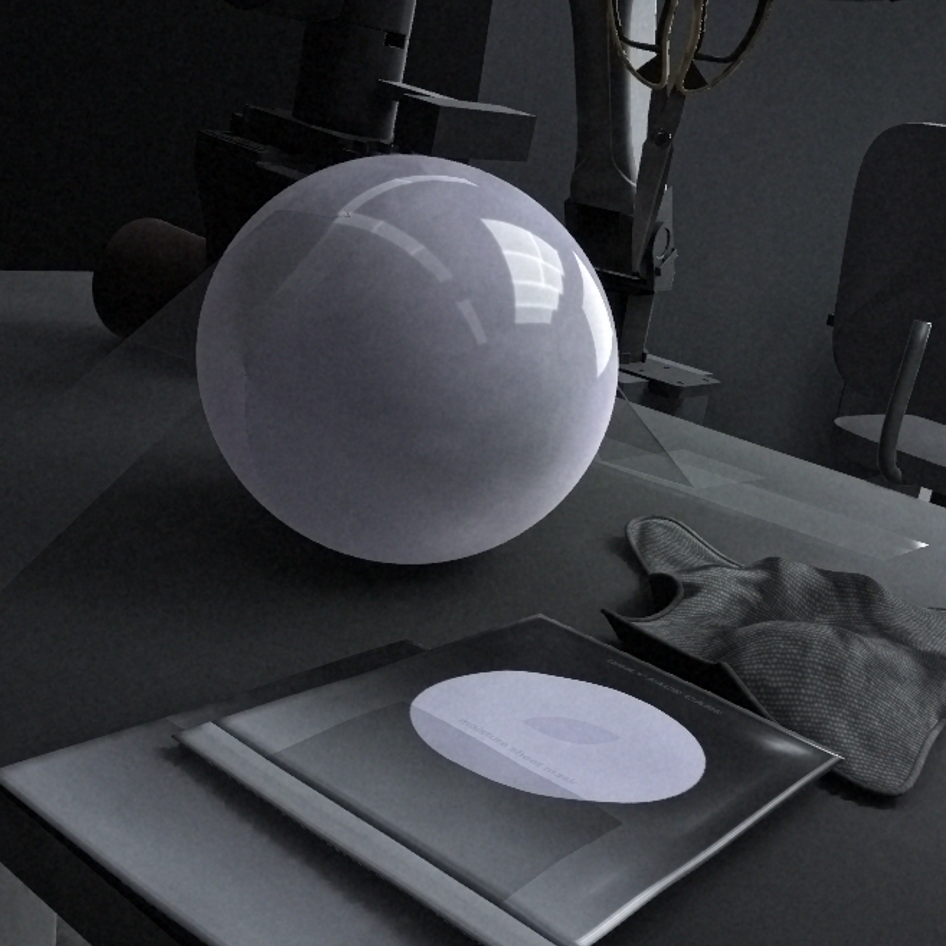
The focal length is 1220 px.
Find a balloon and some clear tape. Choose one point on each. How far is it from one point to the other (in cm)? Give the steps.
Balloon: pixel (406, 343), depth: about 42.8 cm
Clear tape: pixel (758, 501), depth: about 69.8 cm
Difference in the image plane: about 17.9 cm
Depth difference = 69.8 - 42.8 = 27.0 cm
Distance = sqrt(difference in the image plane^2 + depth difference^2) = sqrt(17.9^2 + 27.0^2) = 32.4 cm
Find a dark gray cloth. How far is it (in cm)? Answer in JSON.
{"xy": [837, 670], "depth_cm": 42.6}
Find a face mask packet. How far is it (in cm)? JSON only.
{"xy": [657, 775], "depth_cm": 35.1}
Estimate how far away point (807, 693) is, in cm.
41.9
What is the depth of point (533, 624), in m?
0.45
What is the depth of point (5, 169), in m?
1.57
